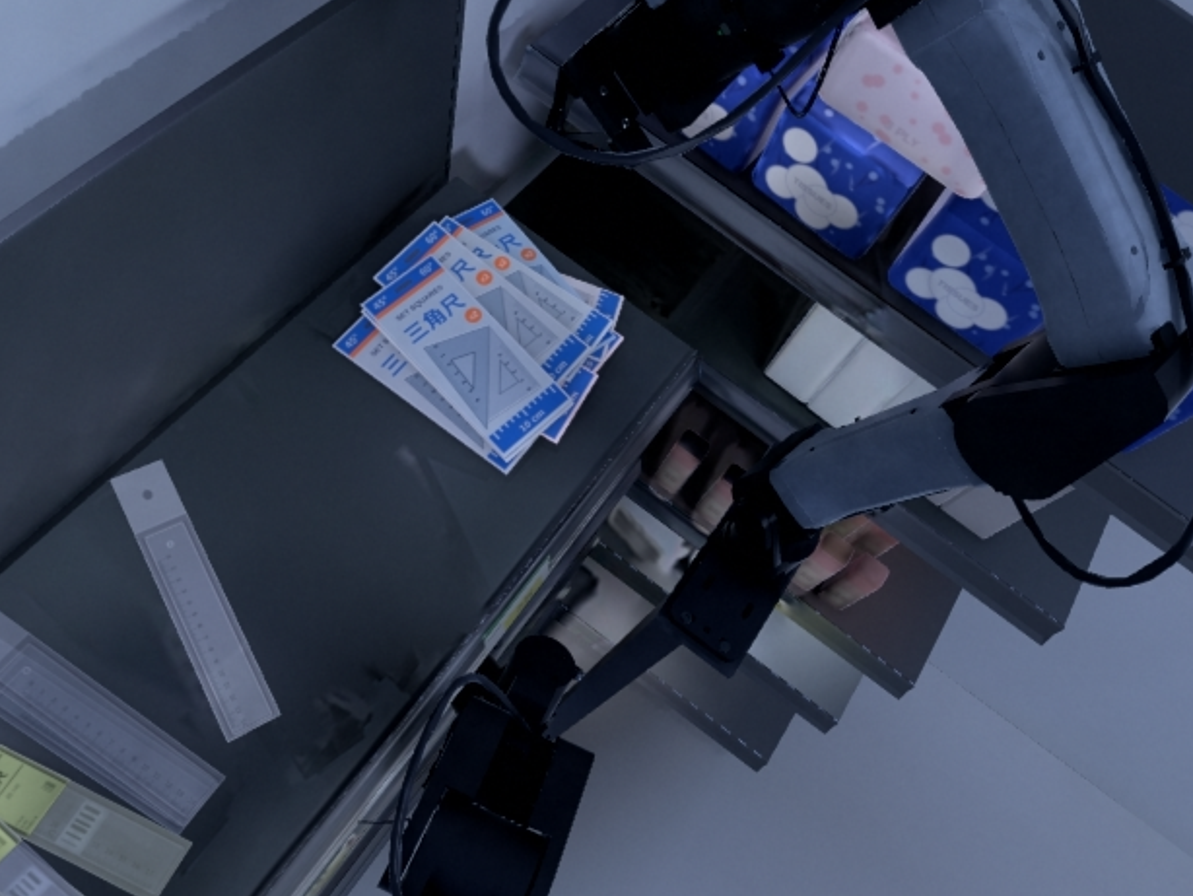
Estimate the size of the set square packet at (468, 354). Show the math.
Real size ≈ 19.1 cm
Edge pixels: (396, 277), (538, 429)
Apparent size = √((538 - 396)² + (429 - 277)²) = 208 px
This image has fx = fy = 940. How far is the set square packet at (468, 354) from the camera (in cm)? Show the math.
Distance = focal length × real size / apparent size = 940 × 19.1 / 208 = 86.3 cm
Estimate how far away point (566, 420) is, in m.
0.851
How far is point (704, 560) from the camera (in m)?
0.801
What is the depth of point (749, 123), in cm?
91.4
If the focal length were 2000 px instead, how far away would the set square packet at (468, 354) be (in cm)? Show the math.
Distance = focal length × real size / apparent size = 2000 × 19.1 / 208 = 183.7 cm
